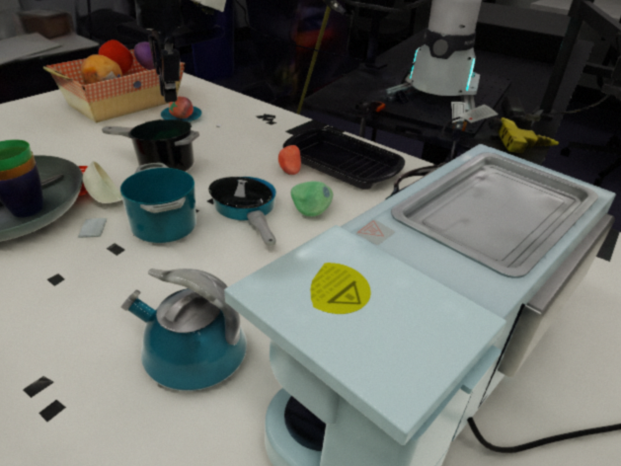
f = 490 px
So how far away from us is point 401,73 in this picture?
143.2 cm.
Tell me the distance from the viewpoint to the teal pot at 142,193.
82.5 cm.
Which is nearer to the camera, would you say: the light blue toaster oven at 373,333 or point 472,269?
The light blue toaster oven at 373,333.
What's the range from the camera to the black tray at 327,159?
104.8 cm.
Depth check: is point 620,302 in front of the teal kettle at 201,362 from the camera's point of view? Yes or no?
No.
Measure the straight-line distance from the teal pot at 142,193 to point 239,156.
27.2 cm.
